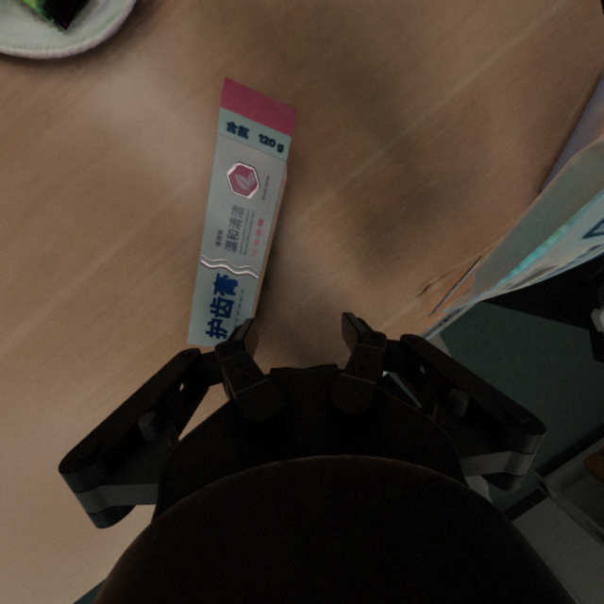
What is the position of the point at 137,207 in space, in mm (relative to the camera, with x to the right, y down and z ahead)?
(-163, -94, 186)

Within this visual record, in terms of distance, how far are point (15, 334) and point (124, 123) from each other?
0.803 feet

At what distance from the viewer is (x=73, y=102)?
0.520 ft

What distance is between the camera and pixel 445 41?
190 millimetres

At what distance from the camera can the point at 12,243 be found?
0.178m

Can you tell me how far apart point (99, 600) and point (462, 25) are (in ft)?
1.312

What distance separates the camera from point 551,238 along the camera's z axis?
0.071 metres

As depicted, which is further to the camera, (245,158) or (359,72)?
(359,72)

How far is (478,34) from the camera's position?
193 millimetres

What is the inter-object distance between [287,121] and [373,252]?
159mm

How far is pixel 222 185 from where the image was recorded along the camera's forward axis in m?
0.158

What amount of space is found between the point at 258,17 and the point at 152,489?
0.317m

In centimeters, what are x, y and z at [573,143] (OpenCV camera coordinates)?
(33.3, -19.4, 23.1)

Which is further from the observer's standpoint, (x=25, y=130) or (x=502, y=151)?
(x=502, y=151)

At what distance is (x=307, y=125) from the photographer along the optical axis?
0.626ft

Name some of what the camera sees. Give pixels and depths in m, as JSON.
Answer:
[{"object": "toothpaste box", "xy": [248, 227], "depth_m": 0.171}, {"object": "white plastic pack", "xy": [552, 228], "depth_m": 0.077}]

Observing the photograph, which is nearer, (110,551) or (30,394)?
(30,394)

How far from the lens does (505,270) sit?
101 millimetres
